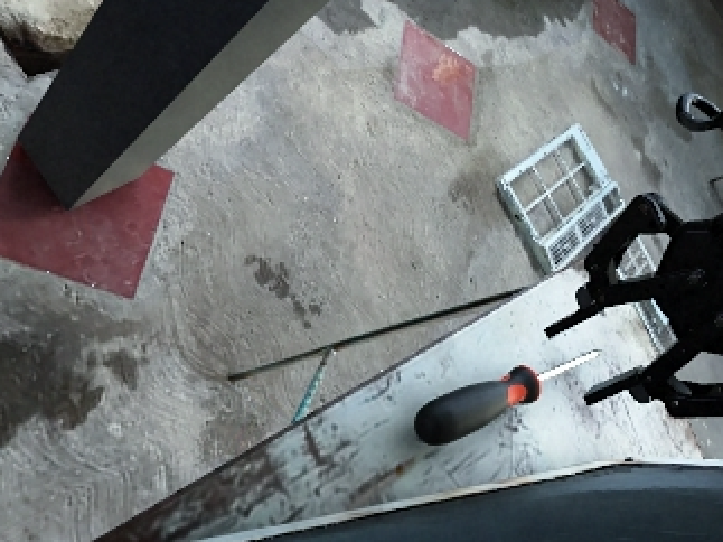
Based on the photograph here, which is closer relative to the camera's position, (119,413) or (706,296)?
(706,296)

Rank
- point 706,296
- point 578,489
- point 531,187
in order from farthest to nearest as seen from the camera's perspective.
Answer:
point 531,187, point 578,489, point 706,296

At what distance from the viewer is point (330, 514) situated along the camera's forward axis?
0.405m

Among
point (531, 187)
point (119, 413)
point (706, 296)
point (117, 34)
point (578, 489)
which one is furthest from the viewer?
point (531, 187)

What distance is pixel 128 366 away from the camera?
116.0 centimetres

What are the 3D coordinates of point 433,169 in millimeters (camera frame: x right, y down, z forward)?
(172, -242, 1651)

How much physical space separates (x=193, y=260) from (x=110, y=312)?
16.2cm

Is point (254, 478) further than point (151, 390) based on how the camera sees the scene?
No

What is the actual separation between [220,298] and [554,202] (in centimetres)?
98.9

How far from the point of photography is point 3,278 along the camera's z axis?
1.086m

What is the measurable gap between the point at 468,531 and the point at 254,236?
105.4 centimetres

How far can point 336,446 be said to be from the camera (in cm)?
41.7

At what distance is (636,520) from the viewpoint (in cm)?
31.3

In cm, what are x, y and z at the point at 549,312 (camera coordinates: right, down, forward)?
(15.1, 3.3, 55.3)

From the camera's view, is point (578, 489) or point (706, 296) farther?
point (578, 489)

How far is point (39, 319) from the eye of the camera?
1.101m

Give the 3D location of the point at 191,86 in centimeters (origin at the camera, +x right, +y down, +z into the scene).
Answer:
(-18.3, -20.3, 78.7)

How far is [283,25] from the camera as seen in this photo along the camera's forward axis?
749 millimetres

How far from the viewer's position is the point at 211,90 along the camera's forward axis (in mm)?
868

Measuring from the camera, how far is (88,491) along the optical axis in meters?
1.094

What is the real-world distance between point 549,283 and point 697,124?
29.3cm

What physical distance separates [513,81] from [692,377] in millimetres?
1062

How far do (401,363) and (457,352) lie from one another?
0.163ft
